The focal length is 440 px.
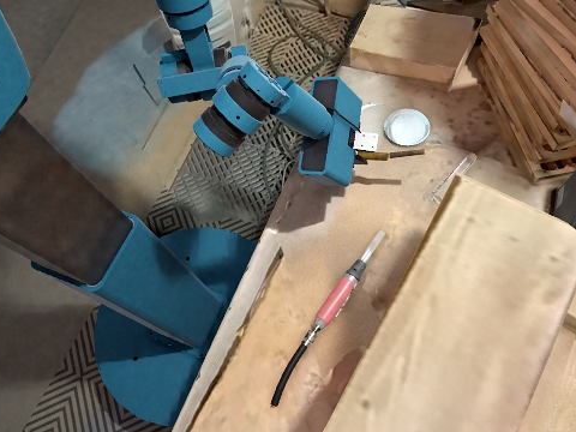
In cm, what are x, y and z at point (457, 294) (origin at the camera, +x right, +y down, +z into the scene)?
(20.5, 9.5, 52.5)

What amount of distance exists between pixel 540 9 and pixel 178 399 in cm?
116.5

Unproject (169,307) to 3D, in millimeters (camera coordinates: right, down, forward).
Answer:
(-253, 197, 964)

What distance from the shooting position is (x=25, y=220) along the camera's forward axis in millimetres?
559

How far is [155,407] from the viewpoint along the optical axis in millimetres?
1168

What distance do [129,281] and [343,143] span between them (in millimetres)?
446

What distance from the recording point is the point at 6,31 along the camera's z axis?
0.441 meters

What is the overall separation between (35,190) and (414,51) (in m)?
0.704

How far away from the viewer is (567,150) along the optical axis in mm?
761

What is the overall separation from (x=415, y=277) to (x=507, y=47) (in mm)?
533

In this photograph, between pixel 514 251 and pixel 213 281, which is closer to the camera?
pixel 514 251

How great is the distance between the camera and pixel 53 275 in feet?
2.436

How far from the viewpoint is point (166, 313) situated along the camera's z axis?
3.138ft

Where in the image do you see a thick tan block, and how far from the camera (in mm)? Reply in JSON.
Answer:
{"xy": [379, 43], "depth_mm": 886}

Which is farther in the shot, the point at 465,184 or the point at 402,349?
the point at 465,184

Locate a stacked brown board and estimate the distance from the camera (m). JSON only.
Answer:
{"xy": [522, 57], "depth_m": 0.742}

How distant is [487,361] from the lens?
0.488m

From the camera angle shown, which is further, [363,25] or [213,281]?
[213,281]

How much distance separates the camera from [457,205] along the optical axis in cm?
57.6
